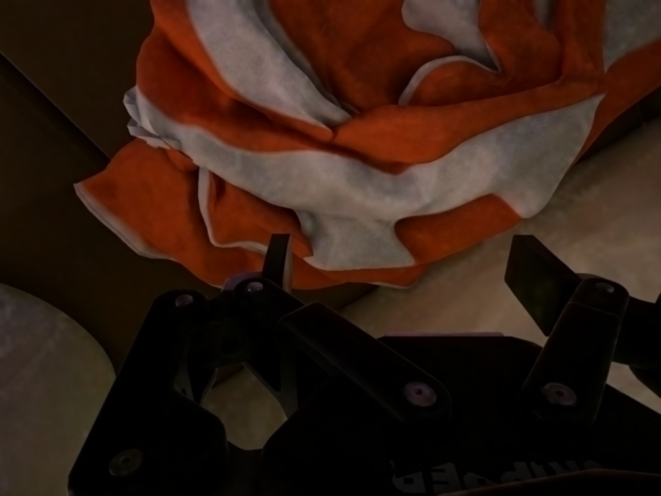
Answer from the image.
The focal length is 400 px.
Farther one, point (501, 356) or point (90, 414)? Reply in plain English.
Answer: The farther one is point (90, 414).
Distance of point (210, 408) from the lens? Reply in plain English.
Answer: I'd say 58.9 cm.
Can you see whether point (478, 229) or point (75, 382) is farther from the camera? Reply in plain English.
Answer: Point (75, 382) is farther.
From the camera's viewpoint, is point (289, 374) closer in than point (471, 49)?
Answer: yes
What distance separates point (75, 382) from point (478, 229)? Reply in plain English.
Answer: Somewhere around 46.9 cm.
